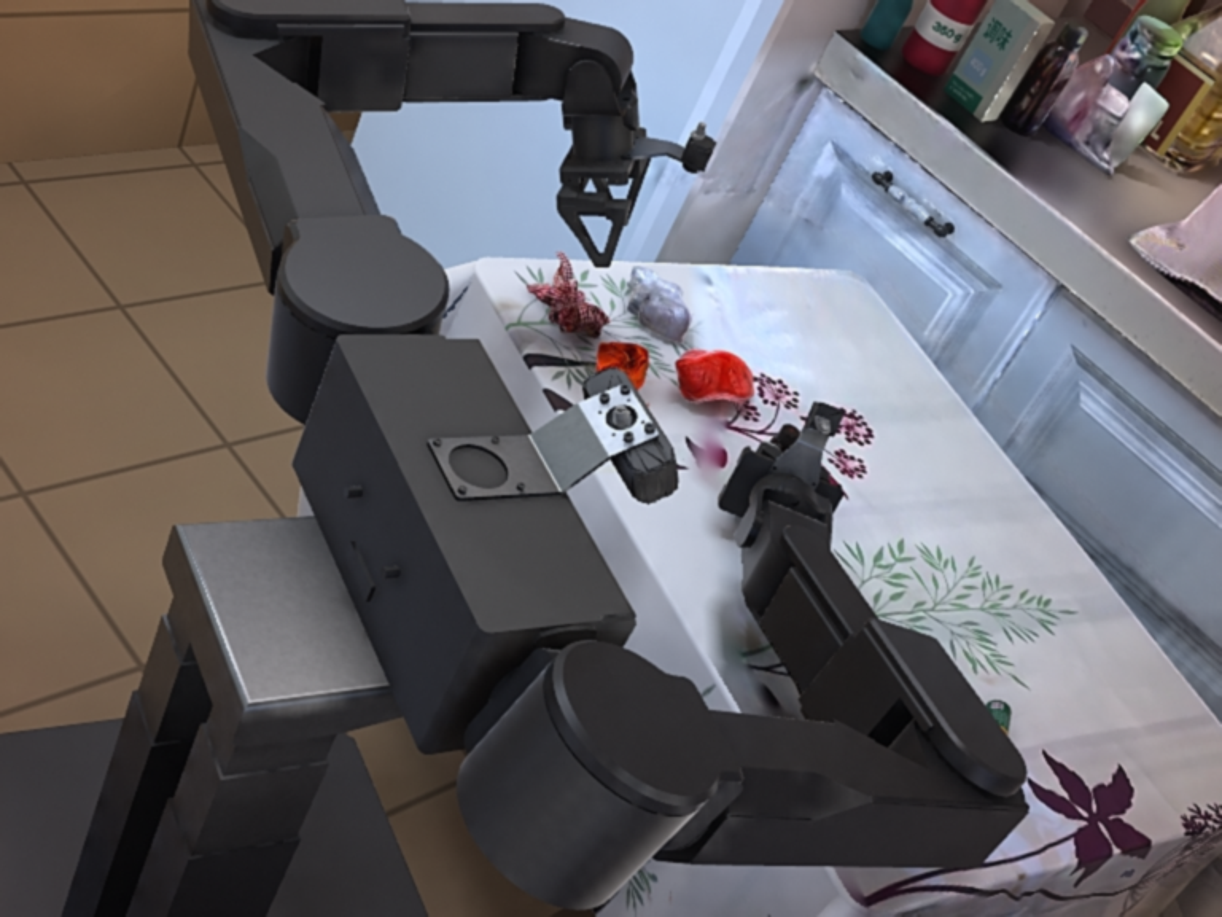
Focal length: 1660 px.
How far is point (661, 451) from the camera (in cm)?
107.0
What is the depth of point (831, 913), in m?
1.303
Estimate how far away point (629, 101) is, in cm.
152.9
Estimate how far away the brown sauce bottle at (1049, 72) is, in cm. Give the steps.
Physical size ~ 14.8 cm
Endpoints: (1012, 131), (1080, 24)
Size in the image = sqrt((1080 - 1012)**2 + (131 - 24)**2) = 127 px
Depth = focal length * physical size / size in the image = 1660 * 14.8 / 127 = 193.4 cm
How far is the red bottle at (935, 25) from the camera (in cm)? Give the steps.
Physical size ~ 6.3 cm
Endpoints: (919, 16), (964, 41)
Size in the image = sqrt((964 - 919)**2 + (41 - 16)**2) = 51 px
Depth = focal length * physical size / size in the image = 1660 * 6.3 / 51 = 205.1 cm
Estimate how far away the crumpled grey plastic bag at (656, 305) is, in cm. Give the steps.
Physical size ~ 5.7 cm
Endpoints: (646, 327), (669, 281)
Size in the image = sqrt((669 - 646)**2 + (327 - 281)**2) = 51 px
Depth = focal length * physical size / size in the image = 1660 * 5.7 / 51 = 185.5 cm
